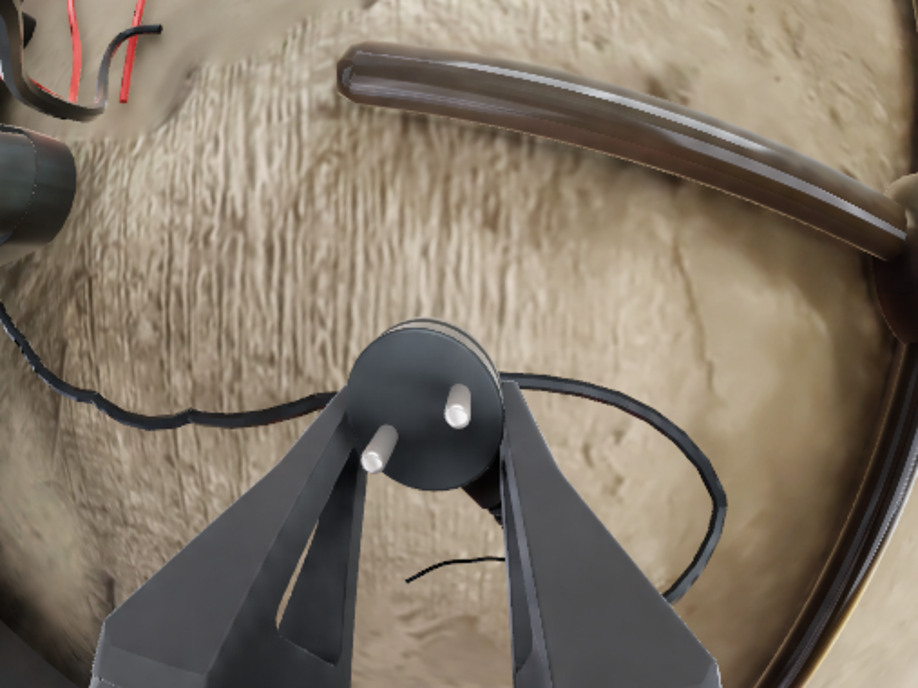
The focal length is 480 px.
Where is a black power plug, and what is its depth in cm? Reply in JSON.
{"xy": [430, 431], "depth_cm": 9.3}
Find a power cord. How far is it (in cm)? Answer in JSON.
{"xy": [185, 419], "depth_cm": 15.9}
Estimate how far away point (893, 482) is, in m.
0.189
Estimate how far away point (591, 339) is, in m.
0.220
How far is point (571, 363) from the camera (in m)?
0.221
